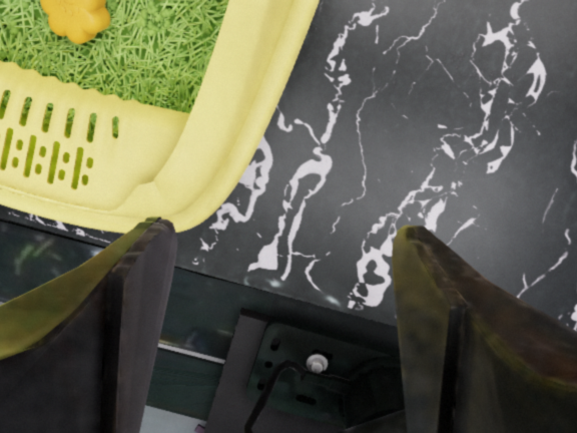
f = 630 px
Can you tell how far the spot at pixel (13, 139) is from the camera in centimeters? Digits only.

34

Tell me: the spot at pixel (142, 20) or the spot at pixel (310, 355), which is nearer the camera?

spot at pixel (142, 20)

At what distance from the camera does the spot at pixel (139, 7) appear in centimeters? Digits only.

38

